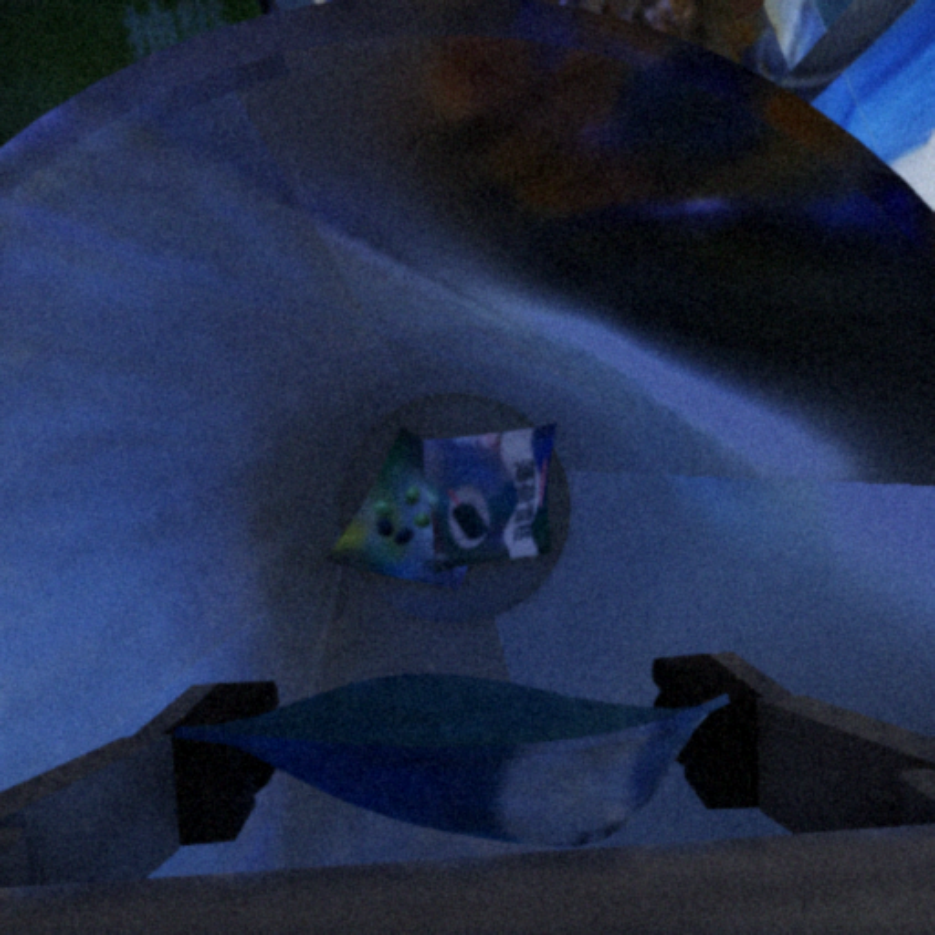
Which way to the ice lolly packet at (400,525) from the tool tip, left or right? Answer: left
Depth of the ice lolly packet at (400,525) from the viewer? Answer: 11.1 in
